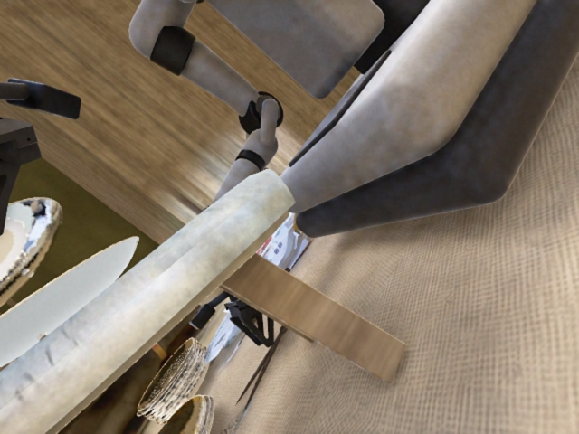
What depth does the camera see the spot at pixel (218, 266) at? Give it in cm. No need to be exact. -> Somewhere near 25 cm.
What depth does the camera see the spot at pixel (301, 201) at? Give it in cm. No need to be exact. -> Somewhere near 59 cm.
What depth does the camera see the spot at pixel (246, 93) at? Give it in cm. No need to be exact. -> Somewhere near 70 cm.
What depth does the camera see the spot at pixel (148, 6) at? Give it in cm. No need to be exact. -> Somewhere near 60 cm.
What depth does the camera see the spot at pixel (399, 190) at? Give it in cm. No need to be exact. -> Somewhere near 37 cm.
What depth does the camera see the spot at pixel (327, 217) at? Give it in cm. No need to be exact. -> Somewhere near 56 cm.
